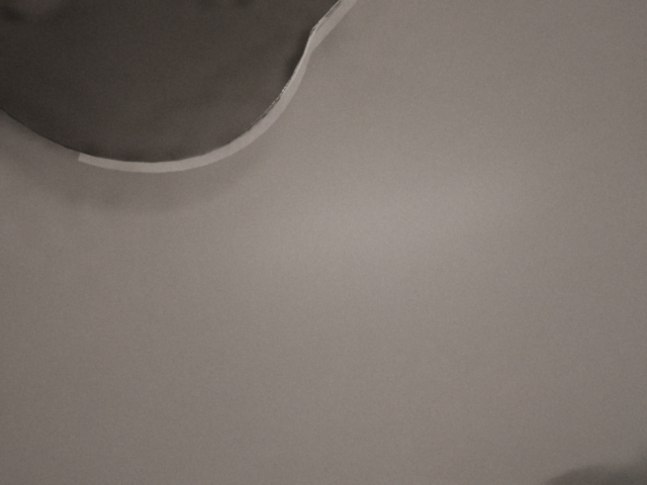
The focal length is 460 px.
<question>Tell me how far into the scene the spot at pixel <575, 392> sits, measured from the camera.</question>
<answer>Approximately 11.1 inches</answer>
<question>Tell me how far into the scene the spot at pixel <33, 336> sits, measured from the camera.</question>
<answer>Approximately 8.0 inches</answer>
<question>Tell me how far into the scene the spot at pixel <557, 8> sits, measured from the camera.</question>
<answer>Approximately 9.7 inches</answer>
